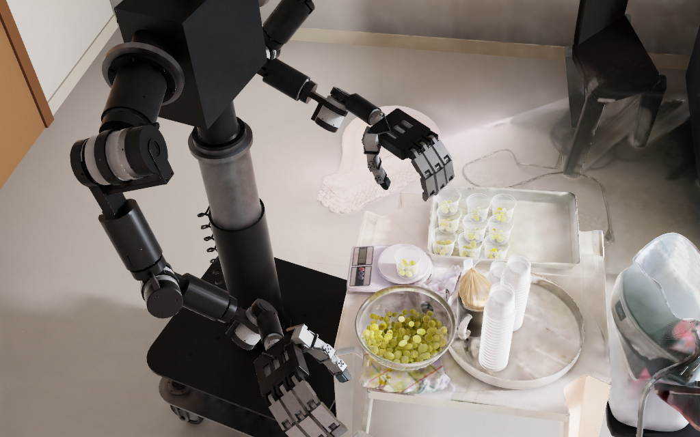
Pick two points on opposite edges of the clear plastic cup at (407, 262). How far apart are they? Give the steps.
True span ≈ 9.1 cm
Edge pixels: (407, 246), (407, 279)
Span in the image = 279 − 246 = 33 px
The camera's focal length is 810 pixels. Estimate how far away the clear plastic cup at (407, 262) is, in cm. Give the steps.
Distance from the camera = focal length × true span ÷ span in the image = 810 × 9.1 ÷ 33 = 223.4 cm
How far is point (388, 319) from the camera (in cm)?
217.5
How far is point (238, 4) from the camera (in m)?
1.817
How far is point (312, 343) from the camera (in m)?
1.722
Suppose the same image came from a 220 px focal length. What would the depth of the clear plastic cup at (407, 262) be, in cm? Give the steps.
Distance from the camera = focal length × true span ÷ span in the image = 220 × 9.1 ÷ 33 = 60.7 cm
